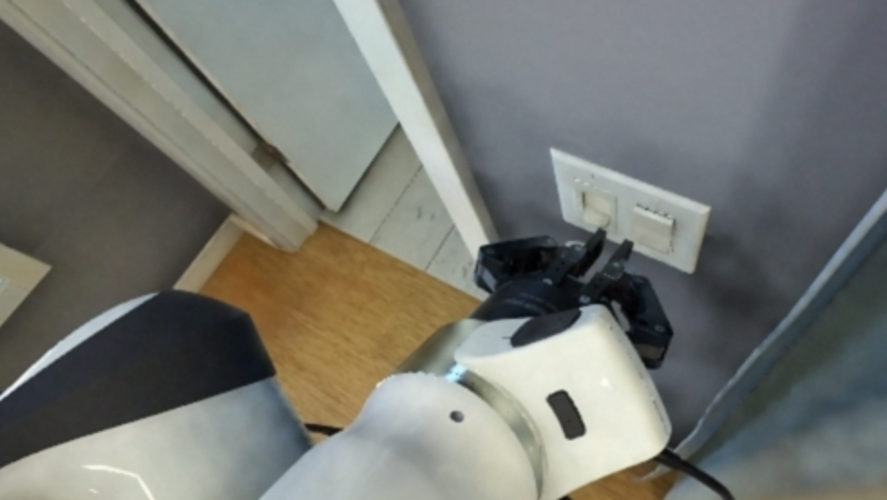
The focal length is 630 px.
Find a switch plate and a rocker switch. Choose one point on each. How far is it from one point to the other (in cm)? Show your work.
Switch plate: at (609, 189), depth ≈ 44.2 cm
Rocker switch: at (647, 232), depth ≈ 46.8 cm
Difference in the image plane ≈ 4.6 cm
Depth difference = 46.8 - 44.2 = 2.6 cm
Straight-line distance = √(difference in the image plane² + depth difference²) = √(4.6² + 2.6²) = 5.3 cm
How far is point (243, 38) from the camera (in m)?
1.32
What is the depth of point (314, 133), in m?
1.64
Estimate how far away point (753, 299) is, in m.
0.49
